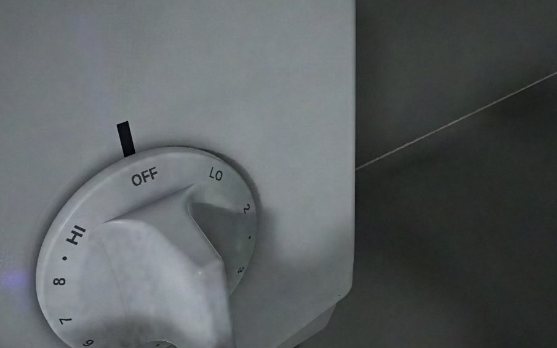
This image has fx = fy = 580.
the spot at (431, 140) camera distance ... 19.3 inches
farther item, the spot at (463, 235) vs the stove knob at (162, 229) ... the spot at (463, 235)
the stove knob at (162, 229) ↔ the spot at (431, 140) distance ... 15.9 inches
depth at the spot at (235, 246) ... 5.8 inches
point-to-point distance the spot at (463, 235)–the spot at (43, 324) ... 13.7 inches
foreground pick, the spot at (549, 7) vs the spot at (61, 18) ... the spot at (61, 18)
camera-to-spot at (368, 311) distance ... 14.6 inches
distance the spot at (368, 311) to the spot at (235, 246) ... 9.7 inches
